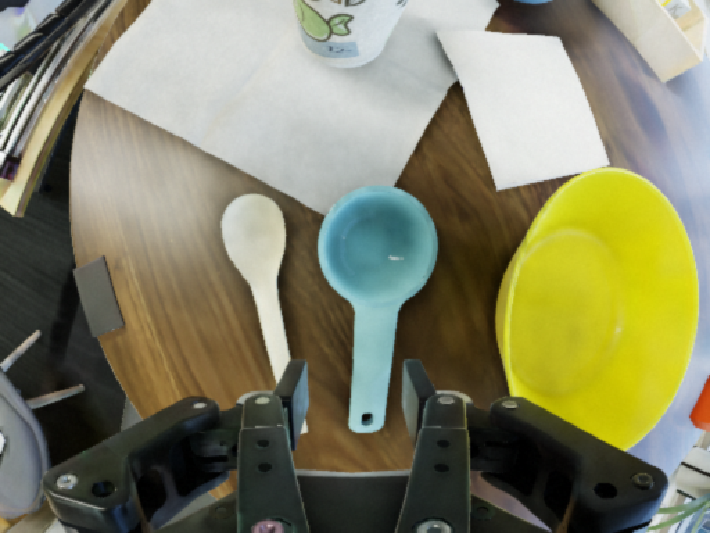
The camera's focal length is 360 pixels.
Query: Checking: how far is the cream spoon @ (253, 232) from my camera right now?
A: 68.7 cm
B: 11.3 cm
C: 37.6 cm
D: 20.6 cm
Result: D
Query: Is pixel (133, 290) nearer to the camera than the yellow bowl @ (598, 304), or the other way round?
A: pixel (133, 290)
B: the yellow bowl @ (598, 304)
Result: A
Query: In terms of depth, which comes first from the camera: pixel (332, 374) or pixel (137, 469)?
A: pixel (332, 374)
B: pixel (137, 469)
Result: B
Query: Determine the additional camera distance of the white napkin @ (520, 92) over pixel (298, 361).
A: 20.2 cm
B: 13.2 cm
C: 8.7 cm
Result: C
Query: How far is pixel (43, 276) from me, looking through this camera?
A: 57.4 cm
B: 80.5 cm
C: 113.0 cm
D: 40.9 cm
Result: C
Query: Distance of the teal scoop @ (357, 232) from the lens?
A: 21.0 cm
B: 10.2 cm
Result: A
